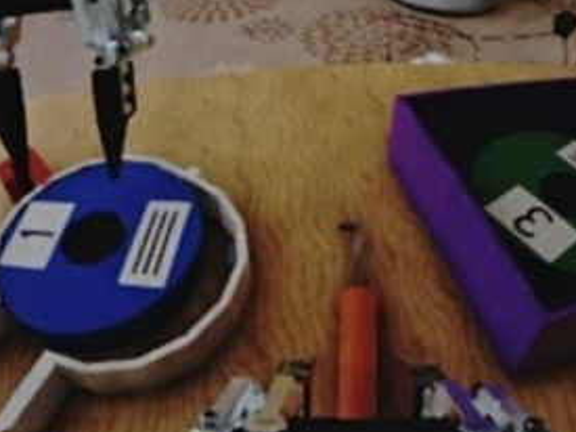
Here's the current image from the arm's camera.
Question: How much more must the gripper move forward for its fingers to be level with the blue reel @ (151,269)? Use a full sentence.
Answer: The remaining forward travel before the fingers are even with the blue reel @ (151,269) is 3.2cm.

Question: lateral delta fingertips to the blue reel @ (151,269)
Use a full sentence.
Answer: To be in line with the blue reel @ (151,269), the fingertips should slide 10.5cm left.

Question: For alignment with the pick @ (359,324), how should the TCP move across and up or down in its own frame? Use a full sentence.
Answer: To line the gripper up with the pick @ (359,324) in its own frame, it should move 0.2cm right and 1.3cm up.

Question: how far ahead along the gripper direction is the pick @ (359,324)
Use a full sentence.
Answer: The remaining forward travel before the fingers are even with the pick @ (359,324) is 1.9cm.

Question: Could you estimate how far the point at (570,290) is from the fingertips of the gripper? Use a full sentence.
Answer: The gap between the jaw tips and the point at (570,290) is about 13.2cm.

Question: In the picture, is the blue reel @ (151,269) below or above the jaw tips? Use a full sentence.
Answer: The blue reel @ (151,269) appears above the jaw tips in the picture.

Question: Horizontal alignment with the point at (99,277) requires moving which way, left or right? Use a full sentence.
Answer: The side of the gripper that the point at (99,277) is on is the left.

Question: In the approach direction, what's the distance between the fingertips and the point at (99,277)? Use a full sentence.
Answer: The axial distance from the jaws to the point at (99,277) is 2.7cm.

